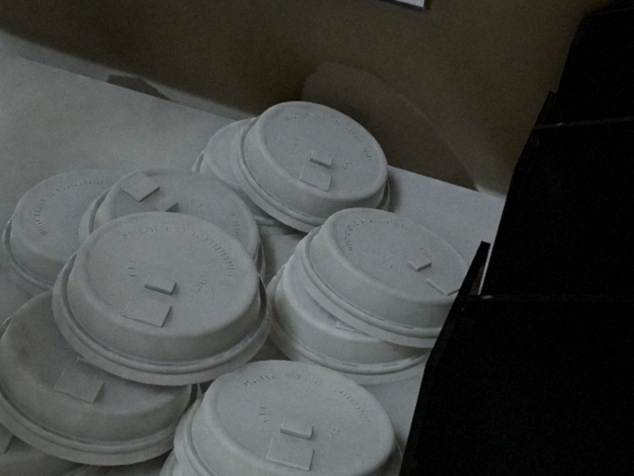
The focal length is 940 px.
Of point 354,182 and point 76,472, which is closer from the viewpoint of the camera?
point 76,472

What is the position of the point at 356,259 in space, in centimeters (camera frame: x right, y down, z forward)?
(1.6, 0.9, 38.6)

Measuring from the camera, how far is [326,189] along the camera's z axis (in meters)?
0.436

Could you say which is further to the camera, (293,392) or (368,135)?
(368,135)

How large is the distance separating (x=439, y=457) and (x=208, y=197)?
0.172 metres

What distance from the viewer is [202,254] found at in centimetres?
36.3

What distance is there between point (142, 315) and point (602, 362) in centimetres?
15.7

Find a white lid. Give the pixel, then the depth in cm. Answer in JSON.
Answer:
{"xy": [413, 302], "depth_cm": 37.5}

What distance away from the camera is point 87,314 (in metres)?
0.334

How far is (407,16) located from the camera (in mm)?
449

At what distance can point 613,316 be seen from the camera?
248 millimetres

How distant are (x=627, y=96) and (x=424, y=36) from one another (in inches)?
3.82

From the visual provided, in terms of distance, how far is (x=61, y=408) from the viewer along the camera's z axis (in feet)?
1.038

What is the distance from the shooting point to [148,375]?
33.0 cm

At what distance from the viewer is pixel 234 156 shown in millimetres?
455

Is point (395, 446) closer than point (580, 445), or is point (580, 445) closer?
point (580, 445)

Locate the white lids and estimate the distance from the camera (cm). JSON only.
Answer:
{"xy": [297, 159], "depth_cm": 44.6}

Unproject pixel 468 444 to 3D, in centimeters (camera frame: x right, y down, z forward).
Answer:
(4.8, 6.6, 29.9)

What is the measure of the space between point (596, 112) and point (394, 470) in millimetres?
203
